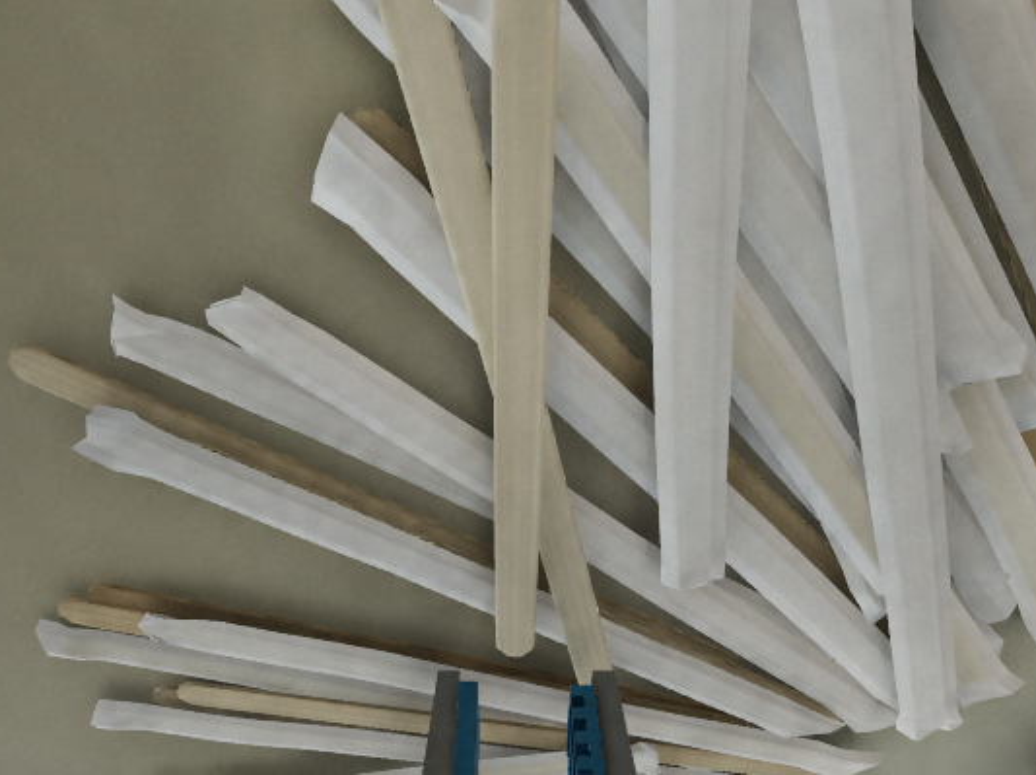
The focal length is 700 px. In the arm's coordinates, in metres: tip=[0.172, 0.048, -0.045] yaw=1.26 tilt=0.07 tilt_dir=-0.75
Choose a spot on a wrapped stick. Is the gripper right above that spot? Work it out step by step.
Wrapped stick: pixel (805, 449)
Where the gripper would land: (526, 609)
Gap right in the picture ≈ 0.039 m
Gap up in the picture ≈ 0.047 m
Picture right, in the arm's axes = (cos(yaw), sin(yaw)) = (cos(1.26), sin(1.26)) = (0.306, 0.952)
Picture up, in the arm's axes = (-sin(yaw), cos(yaw)) = (-0.952, 0.306)
Move = gap right * picture right + gap up * picture up = 0.039 * (0.306, 0.952) + 0.047 * (-0.952, 0.306) = (-0.033, 0.052) m
New position = tip + move = (0.172, 0.048) + (-0.033, 0.052) = (0.139, 0.100) m
Distance to move = sqrt((-0.033)^2 + 0.052^2) = 0.062 m
Lined up (within 0.02 m)? 0.062 >= 0.02, so no
